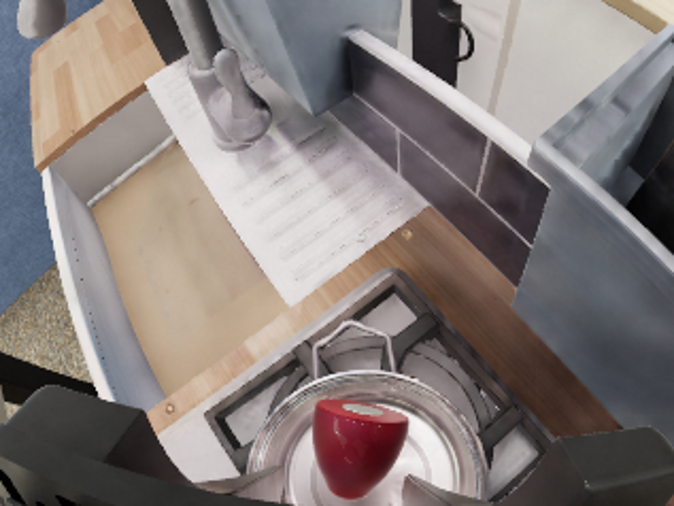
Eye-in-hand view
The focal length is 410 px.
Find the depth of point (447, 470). 6.4 inches
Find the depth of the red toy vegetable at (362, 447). 5.5 inches
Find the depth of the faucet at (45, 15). 7.9 inches
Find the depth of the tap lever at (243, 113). 9.8 inches
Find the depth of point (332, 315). 8.9 inches
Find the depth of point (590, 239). 3.4 inches
